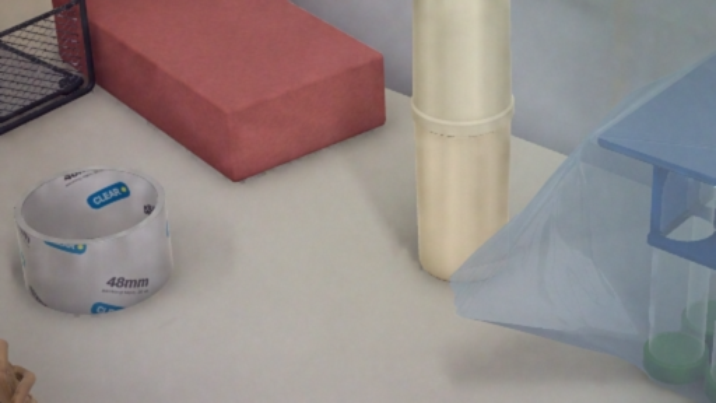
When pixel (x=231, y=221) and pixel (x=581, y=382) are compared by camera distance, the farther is pixel (x=231, y=221).
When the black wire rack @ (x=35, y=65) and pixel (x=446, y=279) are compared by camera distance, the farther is the black wire rack @ (x=35, y=65).
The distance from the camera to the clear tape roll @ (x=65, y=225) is 104 cm.
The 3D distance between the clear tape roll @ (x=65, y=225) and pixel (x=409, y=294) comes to 21 cm.
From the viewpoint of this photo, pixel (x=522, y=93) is 116 cm away.
